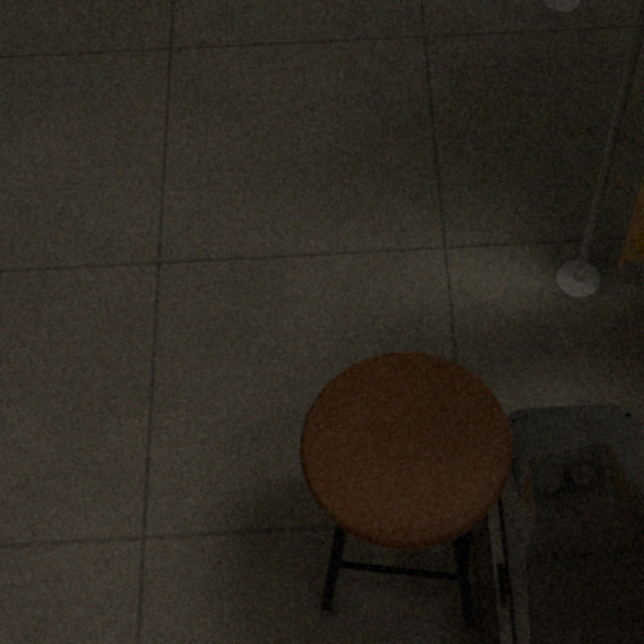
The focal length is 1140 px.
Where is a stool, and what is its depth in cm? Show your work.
Position in the image: (442, 438)
Edge pixels: (303, 474), (500, 496)
Size in the image = √((500 - 303)² + (496 - 474)²) = 198 px
Actual size ≈ 28.6 cm
Distance from the camera = focal length · actual size / size in the image = 1140 · 28.6 / 198 = 164.7 cm
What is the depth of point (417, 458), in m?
1.647
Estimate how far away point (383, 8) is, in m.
2.734
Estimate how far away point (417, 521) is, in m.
1.603
